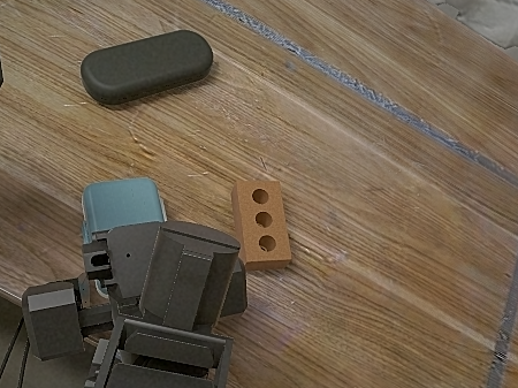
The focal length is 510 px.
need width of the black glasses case I'd say 6.7 centimeters.
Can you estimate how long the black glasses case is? Somewhere around 16.0 centimeters.
